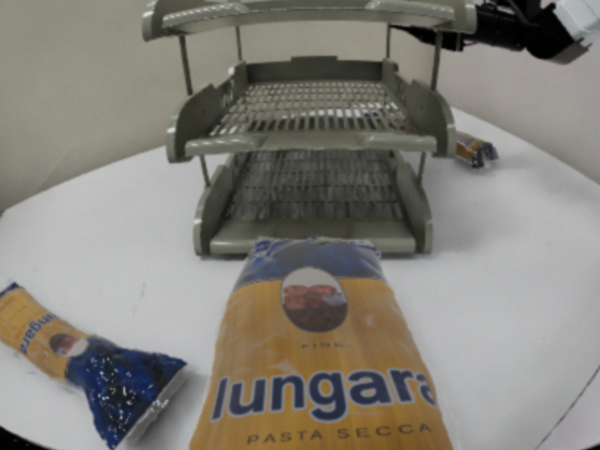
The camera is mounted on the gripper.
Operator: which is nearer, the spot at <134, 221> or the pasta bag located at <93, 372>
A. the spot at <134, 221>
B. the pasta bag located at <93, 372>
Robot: B.
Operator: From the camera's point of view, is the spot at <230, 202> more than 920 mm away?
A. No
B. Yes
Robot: A.
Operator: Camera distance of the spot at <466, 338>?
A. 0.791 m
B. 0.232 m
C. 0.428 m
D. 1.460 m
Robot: B.
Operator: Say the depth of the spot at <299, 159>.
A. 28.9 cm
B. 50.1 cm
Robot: B.
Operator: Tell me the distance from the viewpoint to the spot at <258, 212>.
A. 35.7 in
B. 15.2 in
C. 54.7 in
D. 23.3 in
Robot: B.
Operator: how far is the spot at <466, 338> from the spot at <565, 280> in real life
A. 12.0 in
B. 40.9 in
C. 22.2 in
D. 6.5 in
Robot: D.
